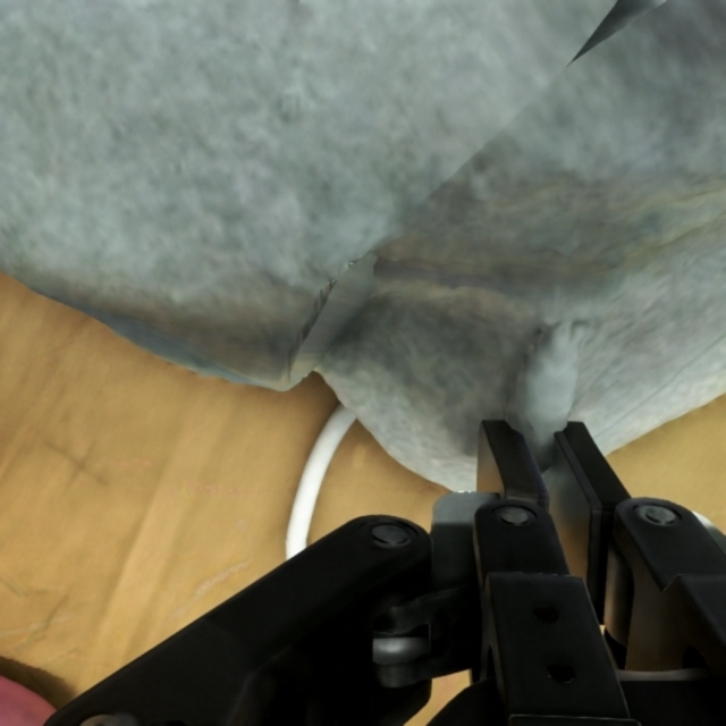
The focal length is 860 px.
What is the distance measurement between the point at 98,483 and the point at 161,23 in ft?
0.44

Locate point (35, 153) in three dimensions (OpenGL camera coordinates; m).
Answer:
(-0.052, 0.033, -0.136)

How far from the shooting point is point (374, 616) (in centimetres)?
10.9

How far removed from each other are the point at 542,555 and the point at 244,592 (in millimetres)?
39

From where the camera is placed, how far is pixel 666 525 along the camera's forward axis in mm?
122

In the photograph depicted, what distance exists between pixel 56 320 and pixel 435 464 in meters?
0.10

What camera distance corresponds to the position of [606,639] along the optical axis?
13.0cm

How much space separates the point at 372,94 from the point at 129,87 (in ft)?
0.12

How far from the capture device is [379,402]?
0.19m

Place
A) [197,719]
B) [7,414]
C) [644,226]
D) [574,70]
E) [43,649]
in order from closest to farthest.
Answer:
1. [197,719]
2. [574,70]
3. [644,226]
4. [7,414]
5. [43,649]

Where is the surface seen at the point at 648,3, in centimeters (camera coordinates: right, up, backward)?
(3.6, 4.6, -10.9)

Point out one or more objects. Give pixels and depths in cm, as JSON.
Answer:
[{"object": "white cord", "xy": [320, 456], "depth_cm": 22.0}]

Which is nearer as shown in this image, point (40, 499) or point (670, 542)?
point (670, 542)

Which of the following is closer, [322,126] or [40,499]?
[322,126]

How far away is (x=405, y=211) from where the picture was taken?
5.06 inches

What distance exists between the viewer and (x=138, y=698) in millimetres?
89

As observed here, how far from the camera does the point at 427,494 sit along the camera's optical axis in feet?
0.76

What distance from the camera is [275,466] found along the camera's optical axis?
0.742 feet
